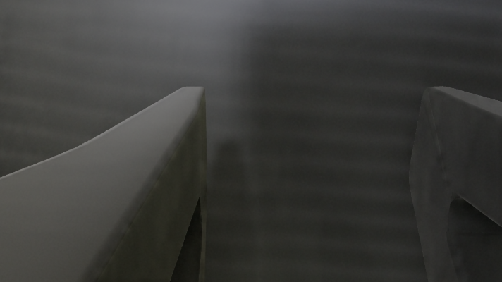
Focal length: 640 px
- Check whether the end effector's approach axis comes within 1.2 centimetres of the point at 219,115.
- No.
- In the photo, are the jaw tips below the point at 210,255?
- No.
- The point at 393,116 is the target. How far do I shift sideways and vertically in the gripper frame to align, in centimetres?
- Move 2.4 centimetres to the right and 2.5 centimetres down.
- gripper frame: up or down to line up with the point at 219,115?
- Move down.
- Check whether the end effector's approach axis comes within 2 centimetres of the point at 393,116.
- No.
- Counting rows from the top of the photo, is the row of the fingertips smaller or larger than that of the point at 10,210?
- The row number is smaller for the fingertips.
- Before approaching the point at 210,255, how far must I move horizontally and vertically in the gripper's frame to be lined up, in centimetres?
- In the gripper's frame, pointing the fingers straight at the point at 210,255 calls for a shift of 1.5 centimetres to the left and 5.2 centimetres down.
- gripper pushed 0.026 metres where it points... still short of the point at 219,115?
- Yes.
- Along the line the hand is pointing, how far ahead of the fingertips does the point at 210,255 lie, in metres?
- 0.032 metres forward.
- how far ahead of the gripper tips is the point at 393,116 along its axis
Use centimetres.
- About 4.4 centimetres, forward only.
